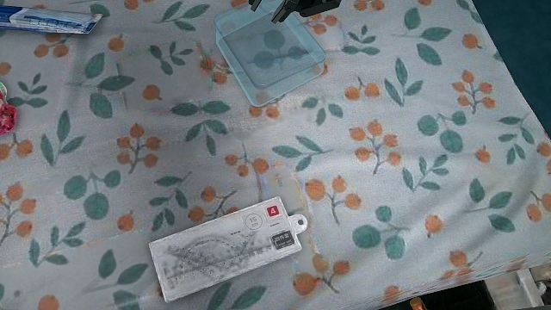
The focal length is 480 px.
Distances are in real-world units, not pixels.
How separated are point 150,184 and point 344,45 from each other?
0.35 m

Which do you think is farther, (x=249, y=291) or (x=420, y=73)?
(x=420, y=73)

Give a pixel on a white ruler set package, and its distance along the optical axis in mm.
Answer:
(228, 238), 608 mm

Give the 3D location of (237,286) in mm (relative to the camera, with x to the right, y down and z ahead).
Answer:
(-47, 161, 593)

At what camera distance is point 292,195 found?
641mm

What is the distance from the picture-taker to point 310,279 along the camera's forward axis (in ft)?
1.97

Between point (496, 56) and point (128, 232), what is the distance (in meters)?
0.59

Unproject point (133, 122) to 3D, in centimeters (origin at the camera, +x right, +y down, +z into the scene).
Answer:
(-19.8, -4.5, 67.4)

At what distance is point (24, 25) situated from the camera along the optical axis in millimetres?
698

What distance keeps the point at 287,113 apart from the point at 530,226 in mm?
357

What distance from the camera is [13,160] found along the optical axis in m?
0.65

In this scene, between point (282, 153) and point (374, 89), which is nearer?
point (282, 153)

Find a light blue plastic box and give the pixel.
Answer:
[272, 92]

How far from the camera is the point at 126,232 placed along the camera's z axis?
0.61 meters

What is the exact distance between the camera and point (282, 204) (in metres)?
0.63

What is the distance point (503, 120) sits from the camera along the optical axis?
69.9 cm

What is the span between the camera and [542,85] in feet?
2.39

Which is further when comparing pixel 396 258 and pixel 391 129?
pixel 391 129

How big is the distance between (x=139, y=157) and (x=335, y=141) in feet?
0.88
